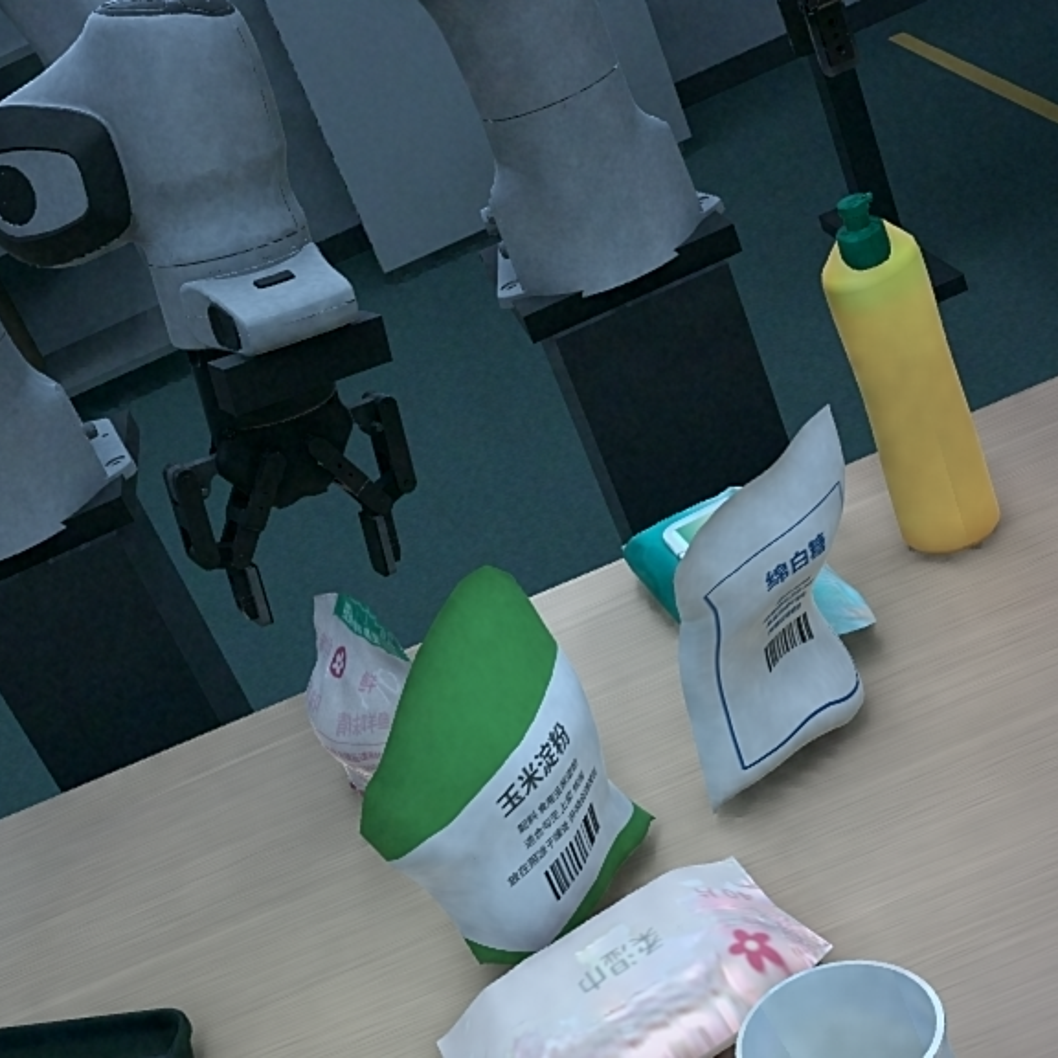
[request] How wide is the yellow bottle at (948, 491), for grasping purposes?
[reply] 0.055 m wide.
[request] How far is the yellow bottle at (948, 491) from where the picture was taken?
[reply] 1.011 m or so.
